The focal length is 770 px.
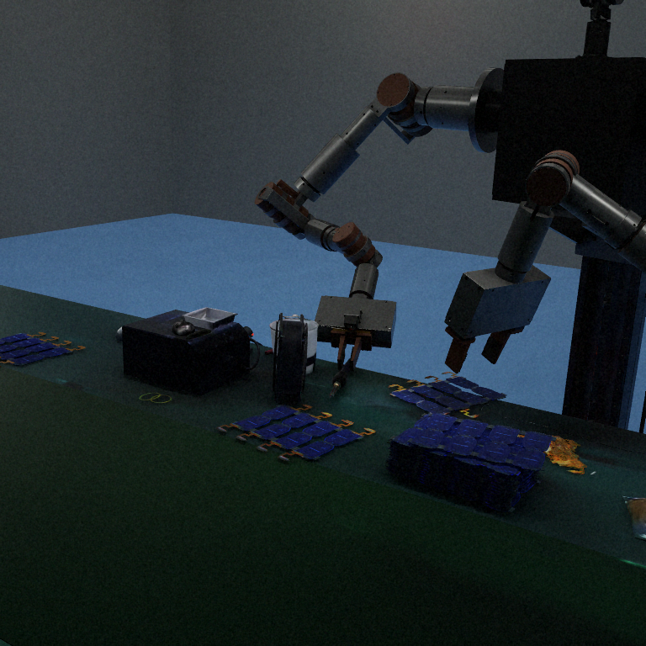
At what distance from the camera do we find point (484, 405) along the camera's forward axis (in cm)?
125.1

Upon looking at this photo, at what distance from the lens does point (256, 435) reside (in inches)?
43.35

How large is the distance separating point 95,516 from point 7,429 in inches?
11.60

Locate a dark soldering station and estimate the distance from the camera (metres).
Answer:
(148, 357), 1.287 metres

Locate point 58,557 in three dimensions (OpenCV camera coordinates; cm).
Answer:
(-27.5, 24.4, 80.2)

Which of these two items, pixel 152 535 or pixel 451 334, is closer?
pixel 152 535

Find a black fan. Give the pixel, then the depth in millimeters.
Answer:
(292, 332), 1214 millimeters

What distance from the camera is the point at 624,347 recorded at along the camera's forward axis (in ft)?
5.568

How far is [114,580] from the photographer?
2.517ft

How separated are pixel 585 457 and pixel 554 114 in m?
0.696

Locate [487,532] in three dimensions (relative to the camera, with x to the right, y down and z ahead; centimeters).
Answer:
(18.7, 23.9, 87.9)

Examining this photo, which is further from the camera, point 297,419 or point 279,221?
point 279,221

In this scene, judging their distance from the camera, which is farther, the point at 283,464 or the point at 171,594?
the point at 283,464

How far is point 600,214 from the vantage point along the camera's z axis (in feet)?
3.335

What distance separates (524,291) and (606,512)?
322 millimetres

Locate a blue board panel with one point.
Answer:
(242, 425)

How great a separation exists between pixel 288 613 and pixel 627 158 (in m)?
1.026

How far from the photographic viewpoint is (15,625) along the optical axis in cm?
69.8

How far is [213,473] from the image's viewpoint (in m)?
0.992

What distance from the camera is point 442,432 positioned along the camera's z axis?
1.005 metres
